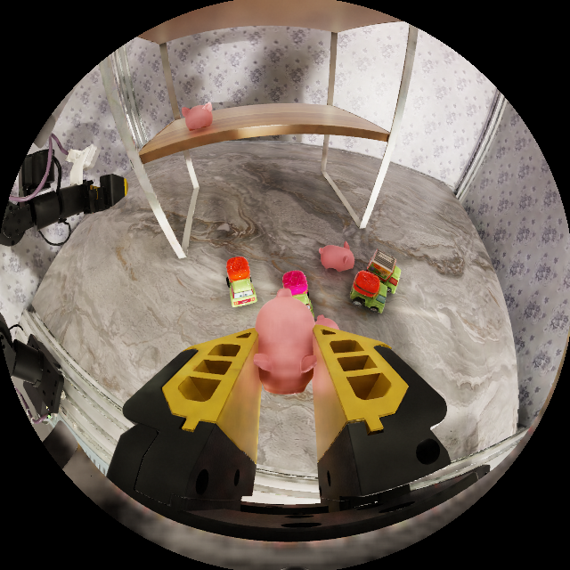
[INFO] estimated depth of the surface at (257, 279): 25 cm.
[INFO] distance from camera to the pink plastic toy at (292, 337): 8 cm.
[INFO] the surface at (370, 211)/the surface at (428, 332) farther from lens: The surface at (370, 211).
